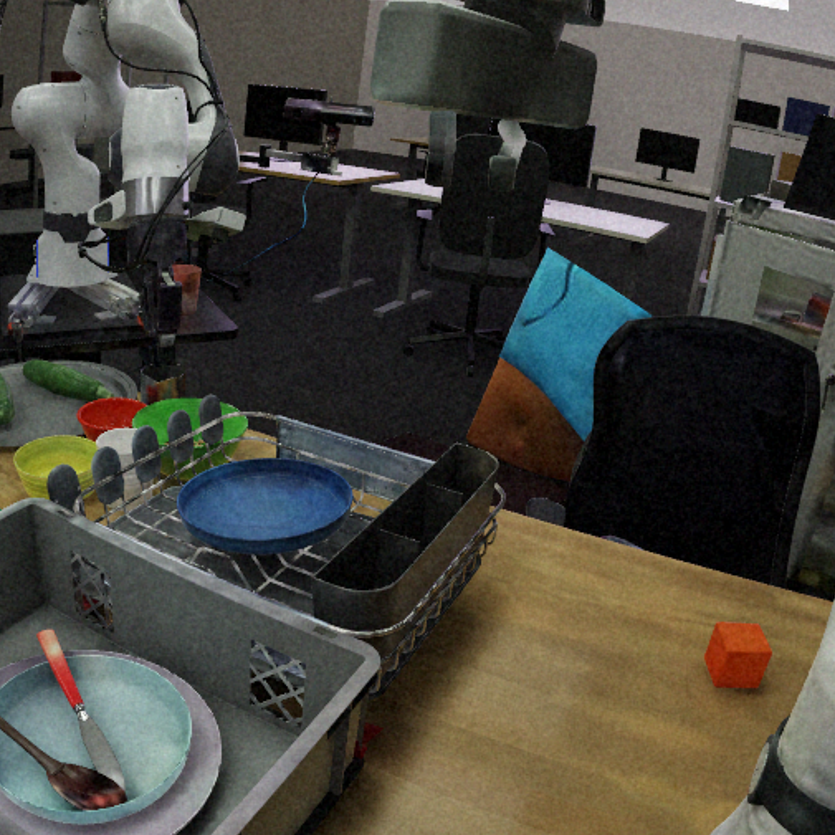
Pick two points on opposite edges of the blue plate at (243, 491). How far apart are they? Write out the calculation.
Physical size ≈ 18.6 cm
Edges: (177, 505), (352, 505)
Apparent size = 352 − 177 = 175 px
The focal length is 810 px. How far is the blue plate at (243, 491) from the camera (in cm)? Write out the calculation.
Distance = focal length × physical size / apparent size = 810 × 18.6 / 175 = 86.1 cm
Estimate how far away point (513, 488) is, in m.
2.76
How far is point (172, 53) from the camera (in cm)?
103.1
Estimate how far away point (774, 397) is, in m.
1.29
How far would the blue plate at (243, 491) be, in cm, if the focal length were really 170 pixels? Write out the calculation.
Distance = focal length × physical size / apparent size = 170 × 18.6 / 175 = 18.1 cm
